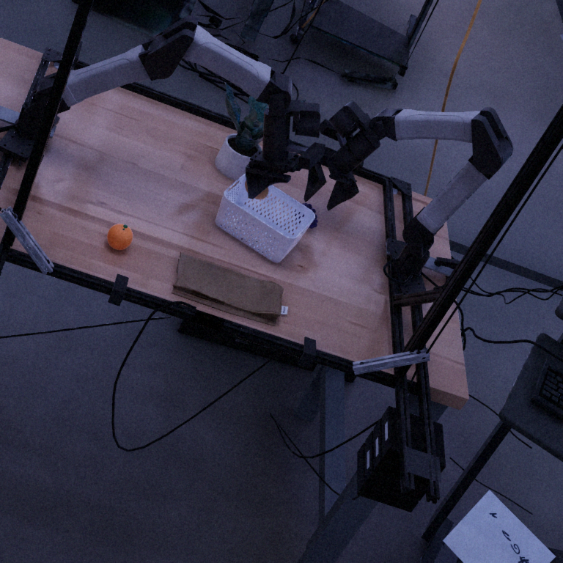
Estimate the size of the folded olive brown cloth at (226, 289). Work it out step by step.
Real size ~ 25.1 cm
Opposite edges: (176, 273), (287, 309)
Size in pixels = sqrt((287 - 176)**2 + (309 - 273)**2) = 117 px
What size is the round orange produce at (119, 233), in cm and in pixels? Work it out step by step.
Real size ~ 5.4 cm
Opposite edges: (119, 223), (119, 249)
Size in pixels = 249 - 223 = 26 px
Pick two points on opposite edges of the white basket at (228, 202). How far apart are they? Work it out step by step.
Real size ~ 20.3 cm
Opposite edges: (224, 192), (298, 240)
Size in pixels = sqrt((298 - 224)**2 + (240 - 192)**2) = 88 px
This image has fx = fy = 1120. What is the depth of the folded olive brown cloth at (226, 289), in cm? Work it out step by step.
Distance from the camera = focal length * real size / size in pixels = 1120 * 25.1 / 117 = 240.3 cm
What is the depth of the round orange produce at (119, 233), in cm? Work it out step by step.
Distance from the camera = focal length * real size / size in pixels = 1120 * 5.4 / 26 = 232.6 cm
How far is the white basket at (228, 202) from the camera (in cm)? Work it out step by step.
Distance from the camera = focal length * real size / size in pixels = 1120 * 20.3 / 88 = 258.4 cm
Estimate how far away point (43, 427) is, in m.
2.997
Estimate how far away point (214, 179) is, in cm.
264.9
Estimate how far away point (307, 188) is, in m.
2.594
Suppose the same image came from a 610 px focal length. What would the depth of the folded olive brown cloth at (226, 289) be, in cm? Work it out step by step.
Distance from the camera = focal length * real size / size in pixels = 610 * 25.1 / 117 = 130.9 cm
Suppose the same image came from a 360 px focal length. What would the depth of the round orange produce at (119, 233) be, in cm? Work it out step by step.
Distance from the camera = focal length * real size / size in pixels = 360 * 5.4 / 26 = 74.8 cm
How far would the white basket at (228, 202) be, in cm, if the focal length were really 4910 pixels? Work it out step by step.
Distance from the camera = focal length * real size / size in pixels = 4910 * 20.3 / 88 = 1132.6 cm
